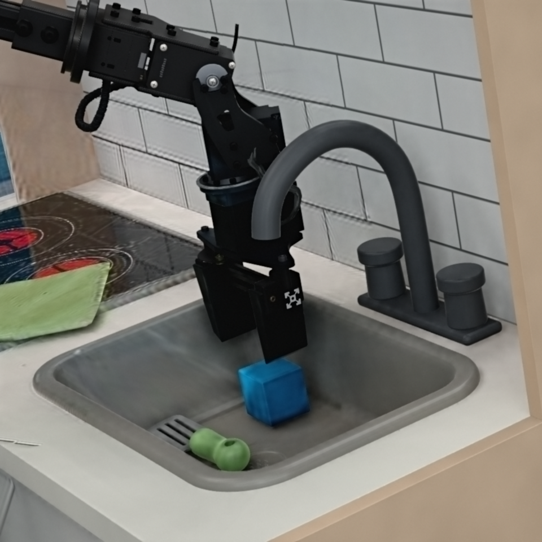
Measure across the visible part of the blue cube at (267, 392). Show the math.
Actual size ≈ 4.1 cm
Endpoints: (243, 398), (305, 385)
Size in the image = sqrt((305 - 243)^2 + (398 - 385)^2) = 63 px
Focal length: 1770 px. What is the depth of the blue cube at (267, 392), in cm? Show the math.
Distance from the camera = focal length * actual size / size in the image = 1770 * 4.1 / 63 = 115.2 cm
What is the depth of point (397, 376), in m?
1.03
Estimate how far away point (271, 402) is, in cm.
107.7
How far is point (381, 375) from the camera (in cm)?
104.2
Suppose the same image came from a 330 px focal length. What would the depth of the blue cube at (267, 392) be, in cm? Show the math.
Distance from the camera = focal length * actual size / size in the image = 330 * 4.1 / 63 = 21.5 cm
